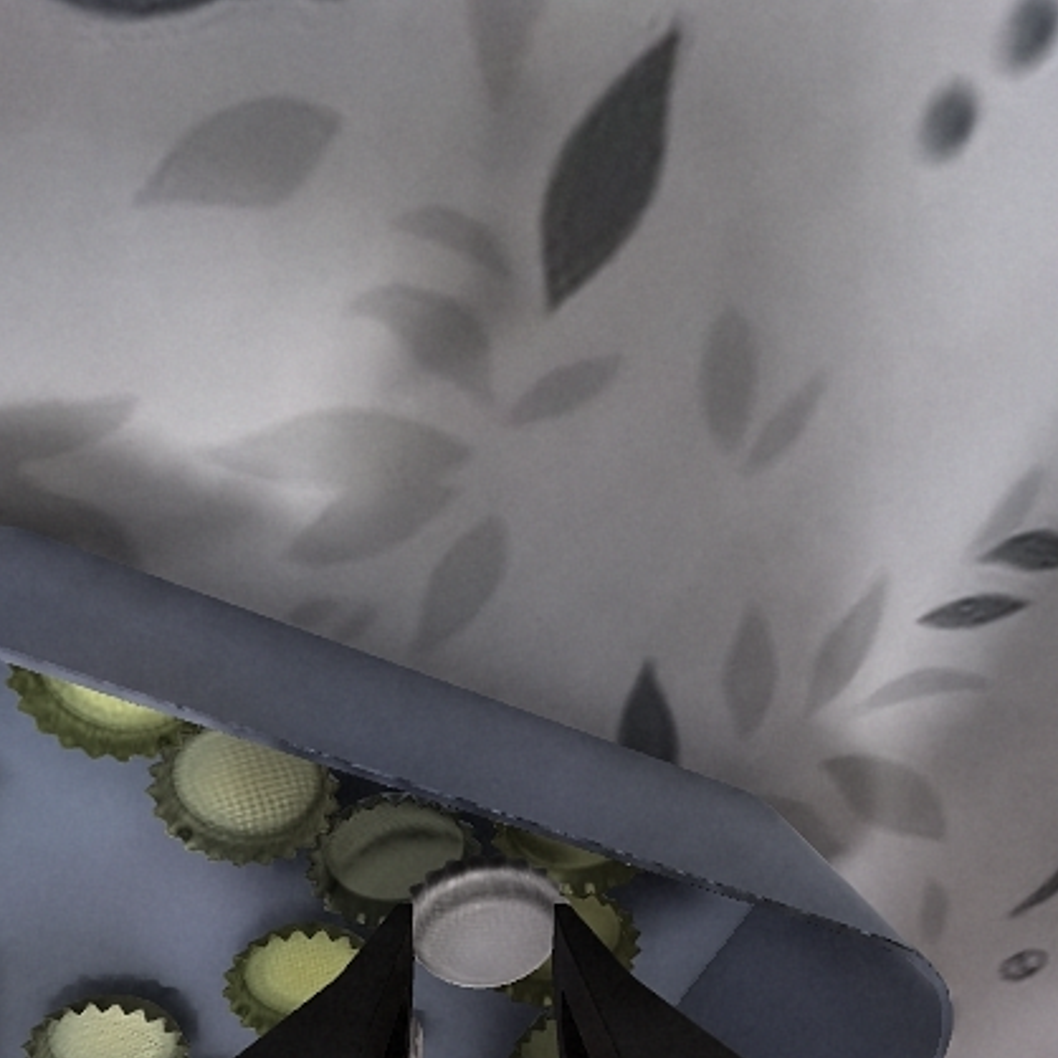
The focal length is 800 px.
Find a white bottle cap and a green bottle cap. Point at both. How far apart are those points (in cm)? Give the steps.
White bottle cap: pixel (504, 922), depth ≈ 14.3 cm
Green bottle cap: pixel (211, 813), depth ≈ 14.2 cm
Offset across the image ≈ 5.6 cm
Depth offset = 14.3 - 14.2 = 0.1 cm
Total distance = sqrt(offset across the image^2 + depth offset^2) = sqrt(5.6^2 + 0.1^2) = 5.6 cm
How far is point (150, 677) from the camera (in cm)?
9.4
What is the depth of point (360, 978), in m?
0.113
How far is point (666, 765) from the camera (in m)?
0.146
